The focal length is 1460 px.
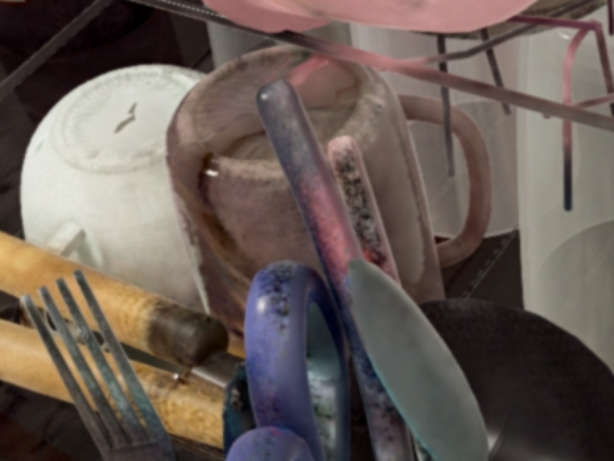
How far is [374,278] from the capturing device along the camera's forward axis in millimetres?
269

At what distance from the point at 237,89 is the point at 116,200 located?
0.068 metres

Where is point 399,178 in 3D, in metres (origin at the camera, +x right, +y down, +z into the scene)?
(0.027, -0.015, 0.419)

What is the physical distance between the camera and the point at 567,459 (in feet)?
1.139

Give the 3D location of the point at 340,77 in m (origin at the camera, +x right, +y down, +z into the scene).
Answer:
(0.010, -0.045, 0.425)

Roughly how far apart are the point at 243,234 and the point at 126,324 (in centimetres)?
4.2

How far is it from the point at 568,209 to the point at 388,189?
0.426ft

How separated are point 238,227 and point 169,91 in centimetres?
10.8

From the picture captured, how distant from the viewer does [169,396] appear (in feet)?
1.332

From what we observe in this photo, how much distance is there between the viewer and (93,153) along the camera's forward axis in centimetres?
48.6

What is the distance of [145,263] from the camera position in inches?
18.83

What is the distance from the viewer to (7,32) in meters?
0.652

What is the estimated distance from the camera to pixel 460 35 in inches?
11.91

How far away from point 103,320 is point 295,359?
38 millimetres

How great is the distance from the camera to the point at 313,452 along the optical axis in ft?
0.878

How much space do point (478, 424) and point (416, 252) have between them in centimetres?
15.1

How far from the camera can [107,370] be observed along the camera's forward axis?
0.274 meters

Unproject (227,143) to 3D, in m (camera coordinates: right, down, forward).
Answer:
(-0.022, -0.025, 0.413)
